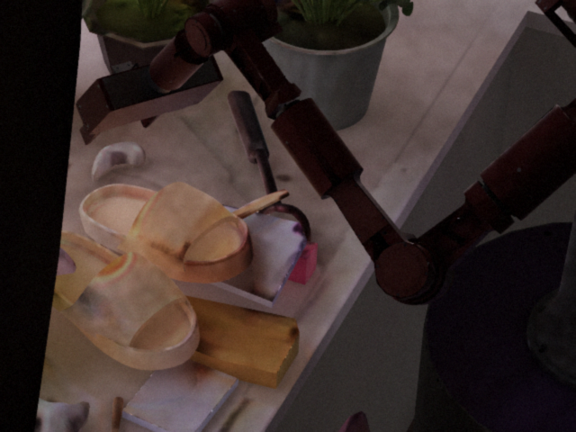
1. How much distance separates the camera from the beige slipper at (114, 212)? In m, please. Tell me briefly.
Maybe 3.04 m.
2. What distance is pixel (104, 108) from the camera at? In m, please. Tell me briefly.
About 2.74 m.
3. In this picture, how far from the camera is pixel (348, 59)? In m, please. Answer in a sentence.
I'd estimate 3.17 m.
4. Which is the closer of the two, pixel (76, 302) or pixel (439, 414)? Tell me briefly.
Closer: pixel (76, 302)
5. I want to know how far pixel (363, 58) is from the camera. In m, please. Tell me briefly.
Approximately 3.18 m.
